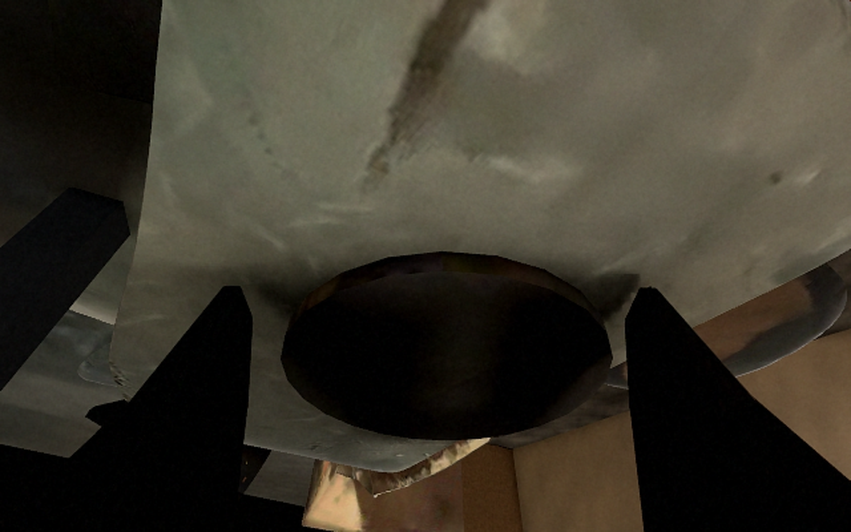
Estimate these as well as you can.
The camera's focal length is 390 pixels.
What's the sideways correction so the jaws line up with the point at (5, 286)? Left: 36.3 centimeters
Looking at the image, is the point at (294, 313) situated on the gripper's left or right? Left
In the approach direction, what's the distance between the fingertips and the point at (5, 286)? 18.4 centimeters
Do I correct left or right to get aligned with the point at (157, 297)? Left
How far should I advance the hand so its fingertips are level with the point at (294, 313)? 0.6 centimeters
